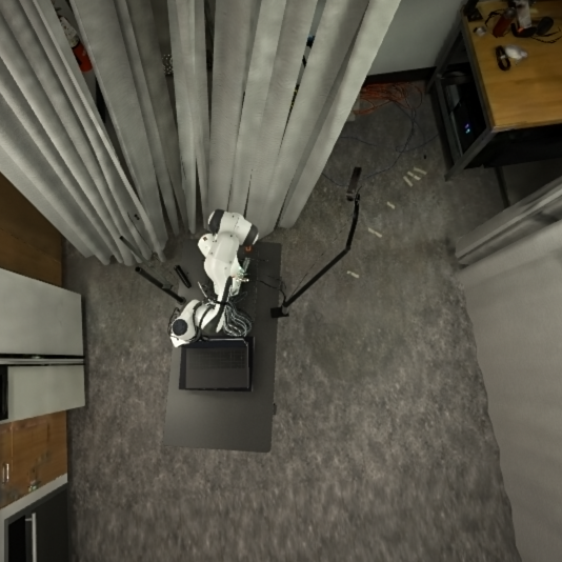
How much further from the lens than the black box @ (252, 347) is point (324, 425)?
Answer: 0.78 m
How far from the camera would you say the wooden kitchen cabinet @ (0, 446) is?
Answer: 2.13 m
Estimate the true distance between the black box @ (252, 347) and the laptop @ (221, 357).
Answer: 0.18 m
For this photo, is point (126, 369) or the laptop @ (221, 357) closer to the camera?
Answer: the laptop @ (221, 357)
How far does point (129, 516) lie from the point of view of this shot?
Answer: 2.80 m
distance from camera to point (518, 322)?
Answer: 2.48 m
